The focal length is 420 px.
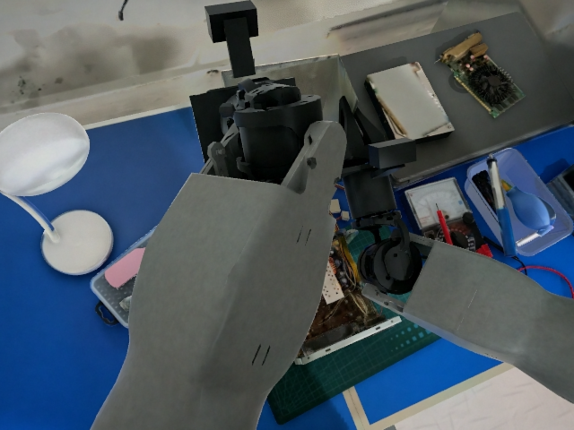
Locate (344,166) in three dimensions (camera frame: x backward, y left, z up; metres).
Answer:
(-0.541, -0.074, 0.063)

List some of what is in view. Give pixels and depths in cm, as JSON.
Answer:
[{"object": "blue air blower bulb", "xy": [534, 206], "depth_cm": 68.7}, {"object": "analog multimeter", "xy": [455, 210], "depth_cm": 69.2}, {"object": "graphics card", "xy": [484, 80], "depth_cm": 74.4}, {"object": "white desk lamp", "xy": [36, 145], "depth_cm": 43.3}]

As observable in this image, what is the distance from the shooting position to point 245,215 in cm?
24.0

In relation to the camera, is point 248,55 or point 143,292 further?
point 248,55

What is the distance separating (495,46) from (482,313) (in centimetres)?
58.1

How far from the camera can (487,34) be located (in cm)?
79.3

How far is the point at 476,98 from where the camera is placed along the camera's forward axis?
2.429 feet

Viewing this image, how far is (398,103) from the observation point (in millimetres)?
698

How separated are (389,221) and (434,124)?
0.932 ft

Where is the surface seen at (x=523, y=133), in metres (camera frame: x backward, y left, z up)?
(-0.727, -0.408, 0.140)

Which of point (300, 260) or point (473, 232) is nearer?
point (300, 260)

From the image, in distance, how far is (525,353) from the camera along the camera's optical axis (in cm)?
41.0

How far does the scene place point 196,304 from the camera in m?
0.230

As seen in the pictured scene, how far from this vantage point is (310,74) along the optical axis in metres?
0.546

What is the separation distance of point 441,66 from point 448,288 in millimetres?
478

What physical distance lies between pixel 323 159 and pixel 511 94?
630 mm

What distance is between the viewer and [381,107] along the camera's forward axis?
0.693 m

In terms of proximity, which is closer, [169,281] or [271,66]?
[169,281]
